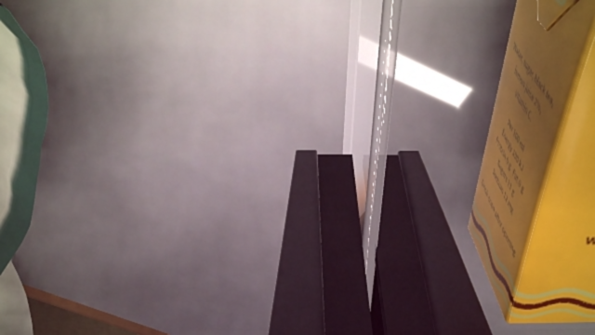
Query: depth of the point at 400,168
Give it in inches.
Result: about 5.3 in
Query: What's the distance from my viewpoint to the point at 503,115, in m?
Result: about 0.175 m
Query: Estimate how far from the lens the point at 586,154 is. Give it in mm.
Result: about 146 mm
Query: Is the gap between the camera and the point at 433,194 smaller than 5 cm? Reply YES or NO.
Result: NO
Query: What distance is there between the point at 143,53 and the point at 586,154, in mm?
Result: about 130 mm
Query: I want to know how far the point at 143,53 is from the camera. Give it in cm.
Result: about 20.2 cm
